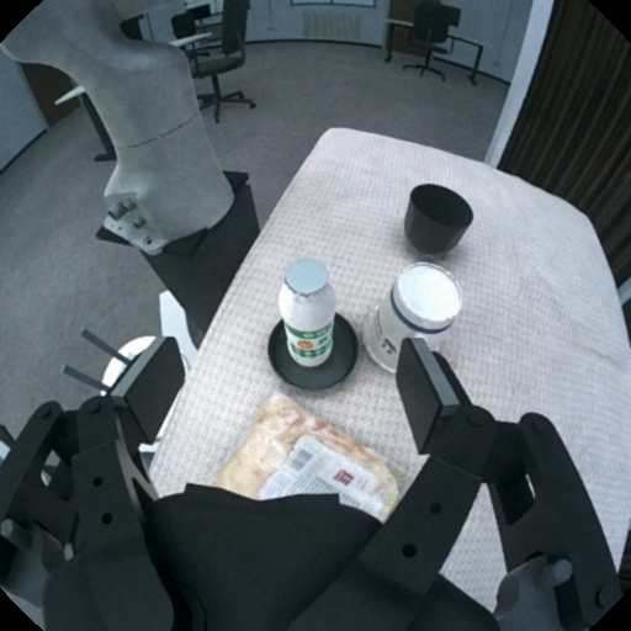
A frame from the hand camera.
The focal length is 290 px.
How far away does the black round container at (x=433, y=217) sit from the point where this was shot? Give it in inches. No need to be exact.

13 inches

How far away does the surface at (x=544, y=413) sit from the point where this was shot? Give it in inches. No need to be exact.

9 inches

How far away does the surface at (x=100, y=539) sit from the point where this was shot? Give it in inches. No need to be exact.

1 inch

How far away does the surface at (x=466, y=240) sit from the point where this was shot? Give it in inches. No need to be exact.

13 inches

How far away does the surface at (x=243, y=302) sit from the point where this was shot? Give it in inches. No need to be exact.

12 inches

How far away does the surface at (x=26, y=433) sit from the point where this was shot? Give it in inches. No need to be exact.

2 inches

